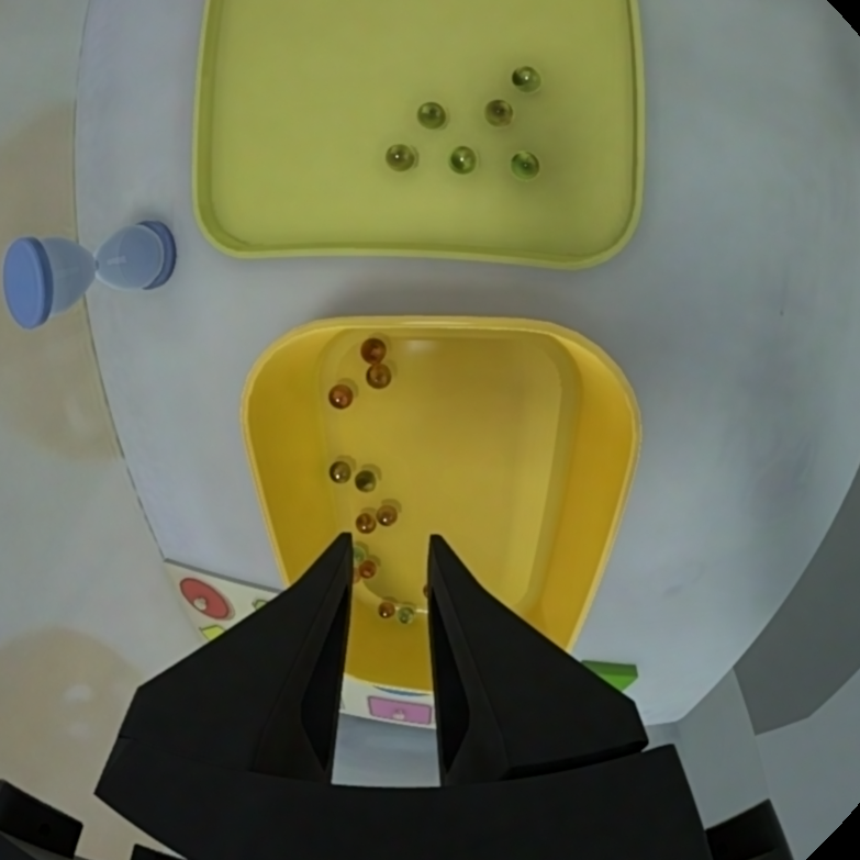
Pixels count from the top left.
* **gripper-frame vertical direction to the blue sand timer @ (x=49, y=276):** up
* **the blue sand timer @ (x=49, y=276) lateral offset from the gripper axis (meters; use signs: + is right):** -0.14
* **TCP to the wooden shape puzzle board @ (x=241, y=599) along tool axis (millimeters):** 130
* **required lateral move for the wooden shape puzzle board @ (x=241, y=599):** left
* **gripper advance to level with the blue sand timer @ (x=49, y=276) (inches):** 2
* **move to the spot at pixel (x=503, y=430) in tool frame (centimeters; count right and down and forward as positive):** (5, 1, 10)
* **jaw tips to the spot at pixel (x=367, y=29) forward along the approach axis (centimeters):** 11
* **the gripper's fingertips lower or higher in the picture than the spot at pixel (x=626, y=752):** higher
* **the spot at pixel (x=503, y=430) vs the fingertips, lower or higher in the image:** higher
